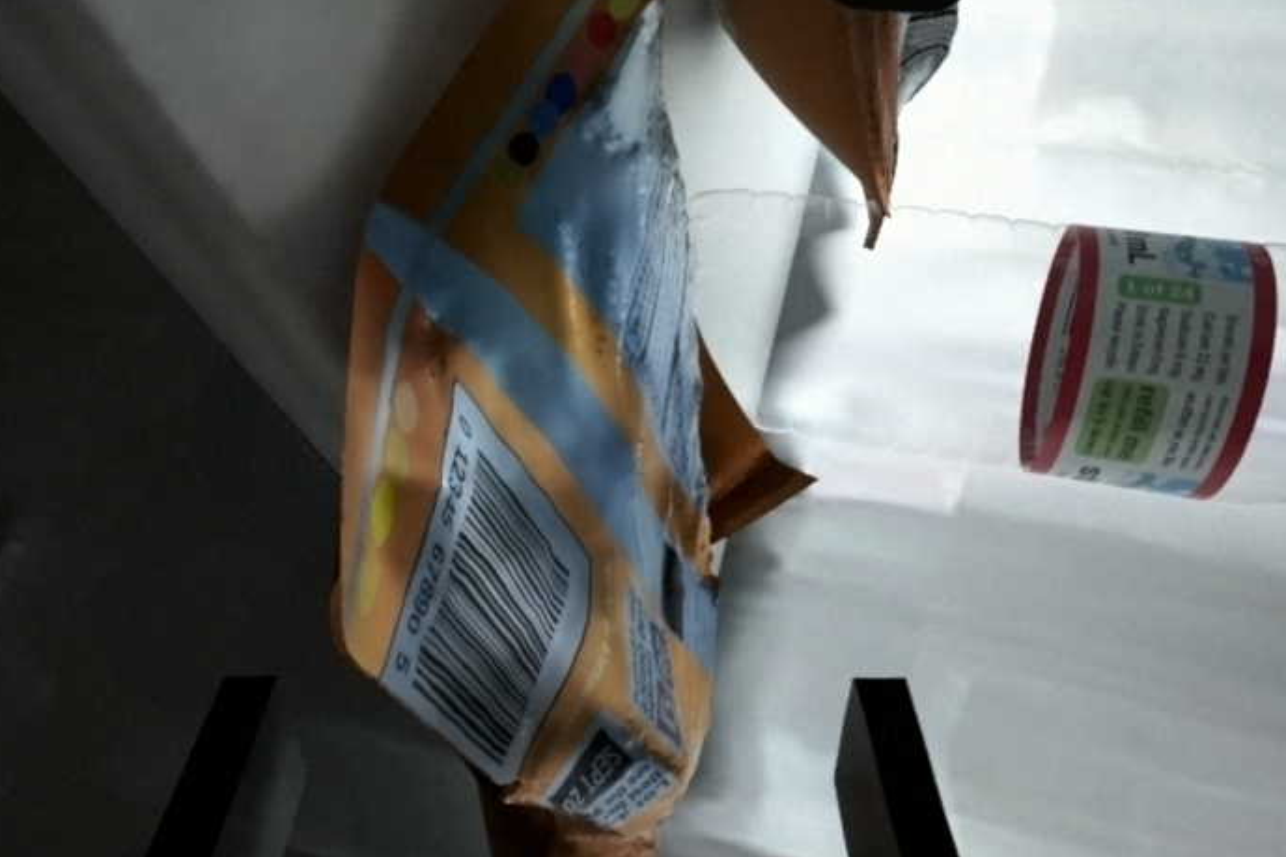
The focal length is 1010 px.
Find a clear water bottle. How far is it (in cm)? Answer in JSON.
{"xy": [958, 316], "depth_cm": 22.9}
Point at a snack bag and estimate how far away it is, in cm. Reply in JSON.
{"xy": [519, 256], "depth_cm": 11.7}
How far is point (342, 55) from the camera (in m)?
0.106
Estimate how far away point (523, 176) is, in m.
0.122
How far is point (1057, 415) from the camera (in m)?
0.229
